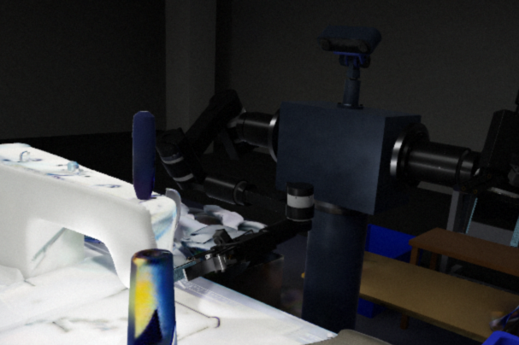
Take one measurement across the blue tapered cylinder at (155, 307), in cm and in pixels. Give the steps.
Real size ≈ 6.8 cm
Opposite edges: (128, 307), (175, 307)
Apparent size = 175 - 128 = 47 px
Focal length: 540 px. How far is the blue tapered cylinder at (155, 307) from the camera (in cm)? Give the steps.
Distance = focal length * real size / apparent size = 540 * 6.8 / 47 = 78.1 cm
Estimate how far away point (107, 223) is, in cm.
88.0
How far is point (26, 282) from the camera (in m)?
1.026
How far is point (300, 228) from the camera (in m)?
1.222
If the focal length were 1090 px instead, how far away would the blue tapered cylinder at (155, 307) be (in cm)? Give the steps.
Distance = focal length * real size / apparent size = 1090 * 6.8 / 47 = 157.7 cm
